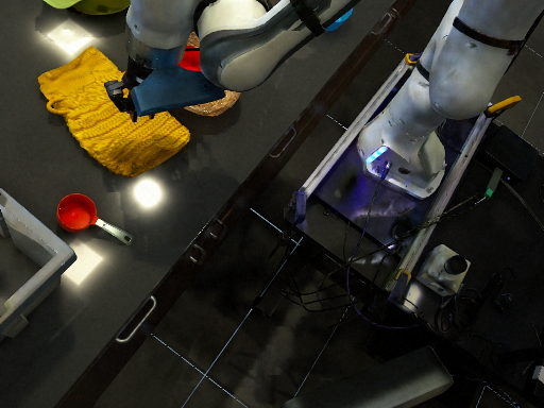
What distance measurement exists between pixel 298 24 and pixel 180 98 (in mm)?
213

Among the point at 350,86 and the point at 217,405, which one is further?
the point at 350,86

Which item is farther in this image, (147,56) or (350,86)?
(350,86)

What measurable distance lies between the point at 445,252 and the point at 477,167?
12.11 inches

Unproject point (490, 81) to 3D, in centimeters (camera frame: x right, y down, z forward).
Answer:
(34.7, -19.5, 78.8)

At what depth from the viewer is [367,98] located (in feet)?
7.65

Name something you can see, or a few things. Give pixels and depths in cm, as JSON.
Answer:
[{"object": "red measuring cup", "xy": [80, 217], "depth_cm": 86.5}, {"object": "off-white box", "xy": [452, 271], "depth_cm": 101.8}, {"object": "black box", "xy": [505, 151], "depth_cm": 122.2}]

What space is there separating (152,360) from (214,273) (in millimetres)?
368

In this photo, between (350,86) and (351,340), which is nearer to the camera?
(351,340)

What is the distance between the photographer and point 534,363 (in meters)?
1.06

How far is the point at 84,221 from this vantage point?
2.843 feet

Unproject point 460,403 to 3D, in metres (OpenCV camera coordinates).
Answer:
(0.627, 0.662, 1.647)

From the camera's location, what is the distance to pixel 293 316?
184.1 cm

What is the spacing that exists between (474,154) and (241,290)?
96.5cm

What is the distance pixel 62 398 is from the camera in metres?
0.76

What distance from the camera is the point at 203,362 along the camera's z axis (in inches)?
66.95

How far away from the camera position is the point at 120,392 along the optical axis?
1604 mm

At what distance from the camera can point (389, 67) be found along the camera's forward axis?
8.018ft
